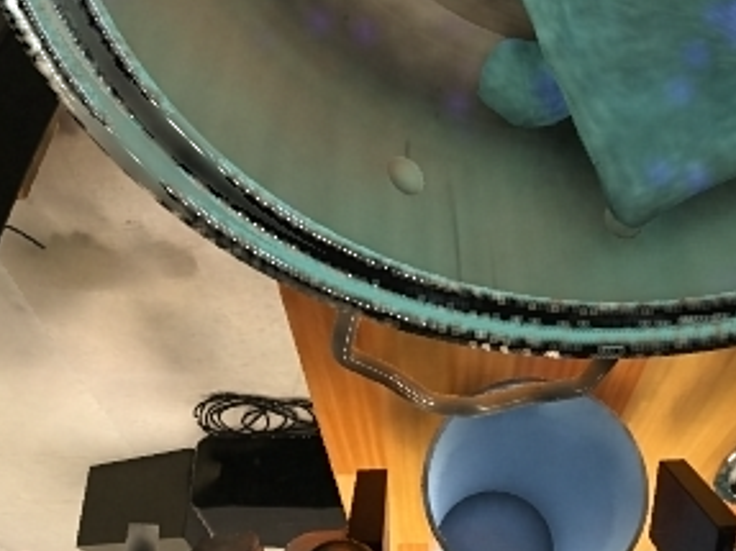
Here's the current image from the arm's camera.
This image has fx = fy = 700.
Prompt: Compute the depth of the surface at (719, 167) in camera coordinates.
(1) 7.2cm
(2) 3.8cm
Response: (1)

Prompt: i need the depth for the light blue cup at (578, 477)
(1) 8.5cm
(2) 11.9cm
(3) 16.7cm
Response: (3)

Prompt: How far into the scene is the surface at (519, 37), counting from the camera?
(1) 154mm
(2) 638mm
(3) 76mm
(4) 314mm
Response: (3)

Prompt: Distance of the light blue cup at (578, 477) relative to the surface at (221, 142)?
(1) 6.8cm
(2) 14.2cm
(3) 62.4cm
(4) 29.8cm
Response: (2)

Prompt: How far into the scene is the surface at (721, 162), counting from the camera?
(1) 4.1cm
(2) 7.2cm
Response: (2)

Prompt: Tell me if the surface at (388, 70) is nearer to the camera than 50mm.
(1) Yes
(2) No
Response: (2)

